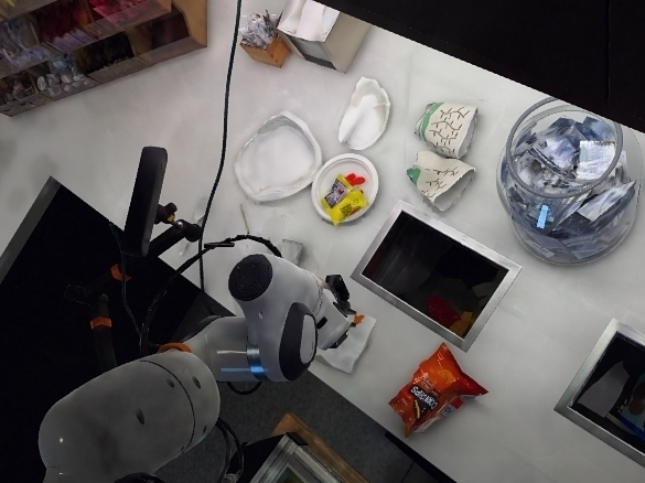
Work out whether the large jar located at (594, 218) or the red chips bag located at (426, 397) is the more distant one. red chips bag
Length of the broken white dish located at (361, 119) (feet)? 0.5
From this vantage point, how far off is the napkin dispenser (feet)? 4.1
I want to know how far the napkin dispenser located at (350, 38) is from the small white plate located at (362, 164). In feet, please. 0.9
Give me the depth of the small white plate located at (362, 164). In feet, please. 4.0
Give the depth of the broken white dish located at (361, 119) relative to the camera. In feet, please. 4.1
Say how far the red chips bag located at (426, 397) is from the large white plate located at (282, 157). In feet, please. 2.1
